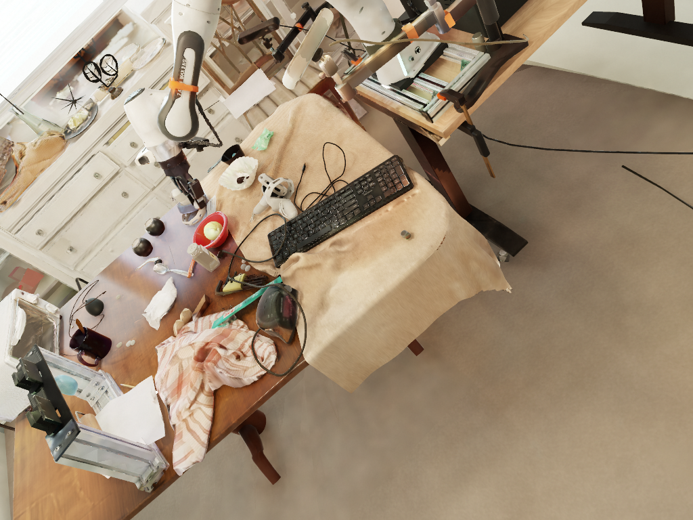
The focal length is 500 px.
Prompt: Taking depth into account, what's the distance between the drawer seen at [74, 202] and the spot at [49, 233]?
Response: It's about 0.22 m.

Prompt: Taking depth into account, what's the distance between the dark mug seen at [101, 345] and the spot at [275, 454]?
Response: It's about 0.83 m.

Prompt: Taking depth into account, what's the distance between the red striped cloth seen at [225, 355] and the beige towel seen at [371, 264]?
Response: It's about 0.44 m.

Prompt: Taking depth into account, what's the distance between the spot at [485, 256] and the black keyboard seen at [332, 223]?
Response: It's about 0.42 m.

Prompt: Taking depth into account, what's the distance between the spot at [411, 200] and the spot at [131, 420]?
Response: It's about 0.96 m.

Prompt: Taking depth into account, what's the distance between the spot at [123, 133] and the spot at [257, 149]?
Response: It's about 1.22 m.

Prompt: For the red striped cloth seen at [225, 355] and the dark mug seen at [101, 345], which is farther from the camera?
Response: The dark mug, by depth.

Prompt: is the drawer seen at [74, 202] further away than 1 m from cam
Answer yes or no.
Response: yes

